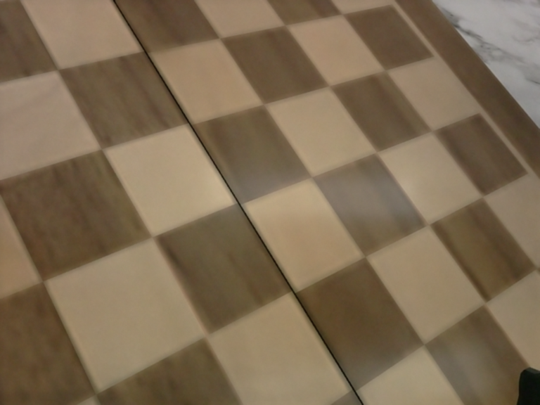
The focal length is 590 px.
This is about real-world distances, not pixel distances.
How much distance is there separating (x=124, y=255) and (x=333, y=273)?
6.0 centimetres

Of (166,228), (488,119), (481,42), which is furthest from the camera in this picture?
(481,42)

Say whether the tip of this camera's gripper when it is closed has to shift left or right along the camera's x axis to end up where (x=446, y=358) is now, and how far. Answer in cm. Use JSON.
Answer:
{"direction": "right", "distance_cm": 5.6}

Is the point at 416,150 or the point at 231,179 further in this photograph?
the point at 416,150

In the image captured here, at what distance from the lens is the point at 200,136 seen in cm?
18.2

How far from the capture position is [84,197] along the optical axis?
0.522 feet

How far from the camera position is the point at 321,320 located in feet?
0.537

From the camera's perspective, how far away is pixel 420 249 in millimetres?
189

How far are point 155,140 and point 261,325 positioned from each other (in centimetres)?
6.3

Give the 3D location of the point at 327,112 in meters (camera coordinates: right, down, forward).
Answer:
(0.020, -0.032, 0.207)

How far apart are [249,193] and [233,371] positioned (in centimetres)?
5.4

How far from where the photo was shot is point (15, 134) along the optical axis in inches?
6.38

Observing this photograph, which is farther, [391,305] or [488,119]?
[488,119]

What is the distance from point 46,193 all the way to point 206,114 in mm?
56

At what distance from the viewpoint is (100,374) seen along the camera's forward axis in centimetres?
13.8

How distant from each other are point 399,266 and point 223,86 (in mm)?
82

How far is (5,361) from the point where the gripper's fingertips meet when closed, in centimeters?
7.2

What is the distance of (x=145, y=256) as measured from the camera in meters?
0.156

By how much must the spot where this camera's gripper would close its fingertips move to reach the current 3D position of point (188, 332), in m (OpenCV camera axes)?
(-0.017, 0.010, 0.060)

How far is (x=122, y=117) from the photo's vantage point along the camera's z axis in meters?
0.176

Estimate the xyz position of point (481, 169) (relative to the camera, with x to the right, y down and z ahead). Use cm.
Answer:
(7.9, -1.2, 21.9)

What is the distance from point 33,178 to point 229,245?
0.056 m

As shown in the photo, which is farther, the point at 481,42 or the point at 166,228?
the point at 481,42

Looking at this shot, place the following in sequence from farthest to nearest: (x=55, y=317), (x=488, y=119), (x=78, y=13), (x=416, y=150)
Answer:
(x=488, y=119)
(x=416, y=150)
(x=78, y=13)
(x=55, y=317)

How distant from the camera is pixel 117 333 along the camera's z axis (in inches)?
5.66

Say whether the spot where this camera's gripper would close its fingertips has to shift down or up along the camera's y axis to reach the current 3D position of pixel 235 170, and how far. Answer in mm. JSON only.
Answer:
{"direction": "up", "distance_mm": 33}

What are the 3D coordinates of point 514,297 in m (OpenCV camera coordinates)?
(0.080, 0.031, 0.192)
